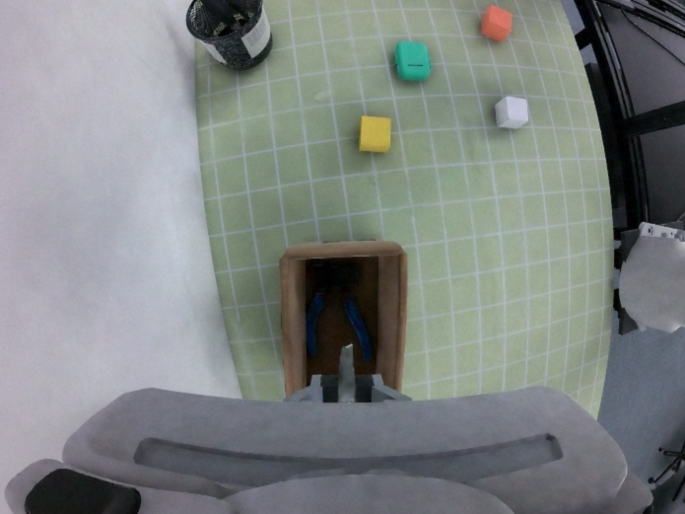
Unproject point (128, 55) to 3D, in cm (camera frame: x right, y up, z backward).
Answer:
(-19.2, 18.1, -21.5)

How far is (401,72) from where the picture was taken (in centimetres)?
36.1

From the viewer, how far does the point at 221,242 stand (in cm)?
39.7

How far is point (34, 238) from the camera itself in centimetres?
12.5

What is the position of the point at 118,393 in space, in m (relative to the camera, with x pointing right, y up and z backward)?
(-0.154, -0.094, -0.178)

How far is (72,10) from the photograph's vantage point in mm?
130

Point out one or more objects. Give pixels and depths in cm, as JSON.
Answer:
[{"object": "white block", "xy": [518, 115], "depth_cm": 35.3}, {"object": "yellow block", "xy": [375, 132], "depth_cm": 35.2}, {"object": "green earphone case", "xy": [405, 56], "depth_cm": 35.5}]

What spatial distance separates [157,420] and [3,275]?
110 mm

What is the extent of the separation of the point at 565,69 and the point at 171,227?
58.4cm

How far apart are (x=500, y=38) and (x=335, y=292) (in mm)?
424

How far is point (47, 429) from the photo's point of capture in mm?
107

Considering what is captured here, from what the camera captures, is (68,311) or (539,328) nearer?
(68,311)

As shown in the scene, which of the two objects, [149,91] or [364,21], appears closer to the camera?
[149,91]

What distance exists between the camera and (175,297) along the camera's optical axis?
0.291m

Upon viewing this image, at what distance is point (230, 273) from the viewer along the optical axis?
0.401m

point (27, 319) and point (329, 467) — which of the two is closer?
point (329, 467)

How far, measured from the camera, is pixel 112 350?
0.183 metres

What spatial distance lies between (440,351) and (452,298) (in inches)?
2.92
